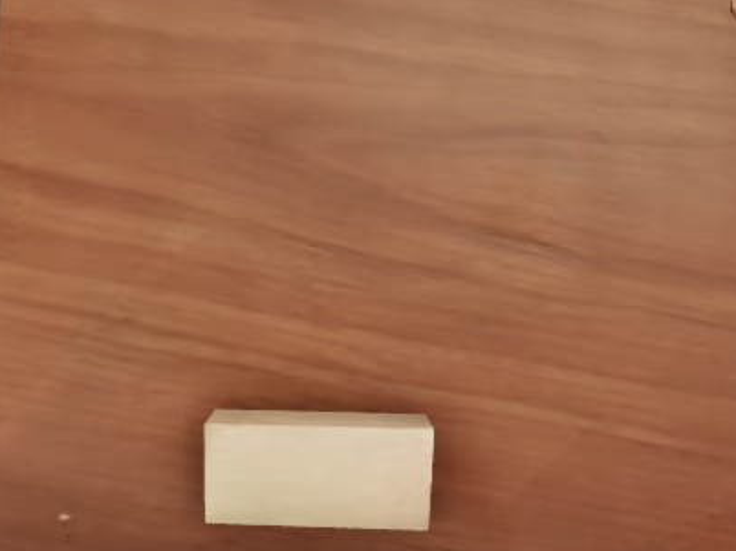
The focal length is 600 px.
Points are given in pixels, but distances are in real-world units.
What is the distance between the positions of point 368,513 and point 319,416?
0.03 meters

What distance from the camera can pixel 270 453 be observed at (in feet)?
0.50

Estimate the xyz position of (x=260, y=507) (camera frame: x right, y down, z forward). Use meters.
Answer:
(-0.029, 0.062, 0.154)

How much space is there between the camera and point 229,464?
0.15 metres

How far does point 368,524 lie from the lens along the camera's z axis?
15.6cm

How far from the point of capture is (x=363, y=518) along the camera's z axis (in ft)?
0.51

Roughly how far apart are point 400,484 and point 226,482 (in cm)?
4.6

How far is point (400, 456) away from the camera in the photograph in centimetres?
15.5

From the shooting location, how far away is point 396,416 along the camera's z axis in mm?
166

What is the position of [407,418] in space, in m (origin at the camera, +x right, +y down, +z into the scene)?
(0.010, 0.039, 0.164)

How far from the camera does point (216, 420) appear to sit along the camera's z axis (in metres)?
0.15

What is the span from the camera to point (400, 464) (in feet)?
0.51

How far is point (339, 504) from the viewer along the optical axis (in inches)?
6.10

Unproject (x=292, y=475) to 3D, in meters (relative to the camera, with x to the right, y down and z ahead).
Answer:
(-0.020, 0.052, 0.154)
